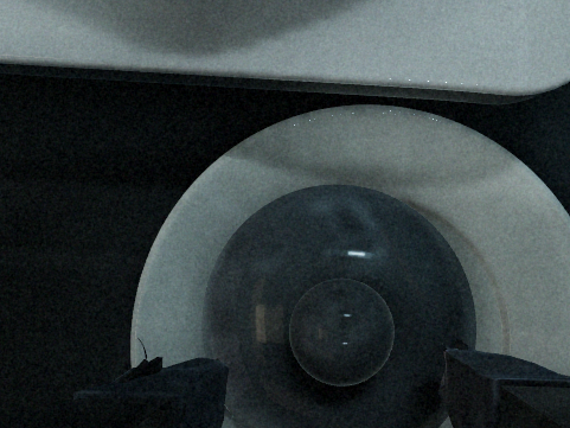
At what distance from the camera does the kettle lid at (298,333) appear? 116 millimeters
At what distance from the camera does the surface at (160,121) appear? 153 millimeters
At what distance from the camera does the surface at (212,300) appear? 136 millimeters
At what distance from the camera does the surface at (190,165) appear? 152 millimeters
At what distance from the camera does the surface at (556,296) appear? 134 millimeters
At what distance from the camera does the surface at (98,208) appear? 152 millimeters
